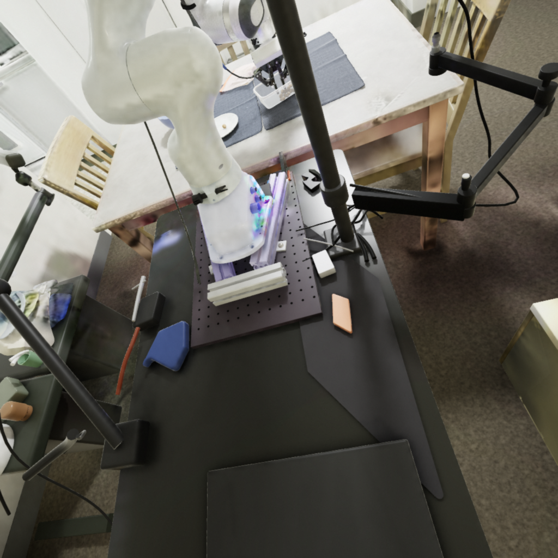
Going by depth from the camera, is the point at (44, 273) the nearer one relative to the point at (109, 197)? Reply YES or NO. NO.
Compute the depth of the chair at (58, 173) in camera coordinates. 117.7 centimetres.
Which is at less depth: the point at (478, 515) or the point at (283, 533)? The point at (283, 533).
Do you think the point at (129, 153) or the point at (183, 4) is closer to the camera? The point at (183, 4).
What distance separates the point at (316, 357) from the camera? 61.0 centimetres.
